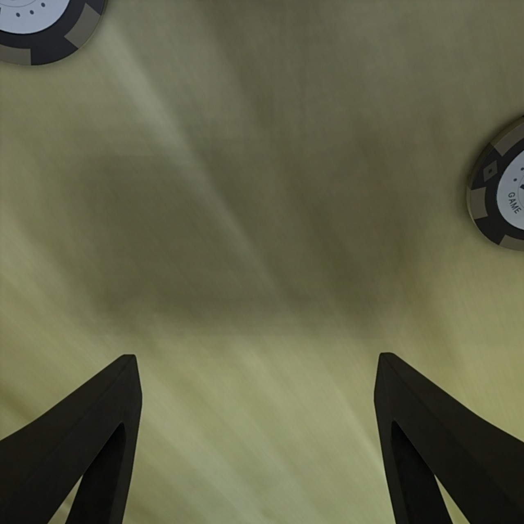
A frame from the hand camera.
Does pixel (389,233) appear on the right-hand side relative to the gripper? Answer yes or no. yes
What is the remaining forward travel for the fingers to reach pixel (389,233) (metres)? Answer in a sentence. Along the tool axis, pixel (389,233) sits beyond the tool tip by 0.038m.
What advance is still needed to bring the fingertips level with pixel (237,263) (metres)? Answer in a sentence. The forward distance from the fingertips along the gripper's axis to pixel (237,263) is 0.039m.
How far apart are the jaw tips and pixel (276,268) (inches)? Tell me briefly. Measured from the fingertips, pixel (276,268) is 1.6in away.
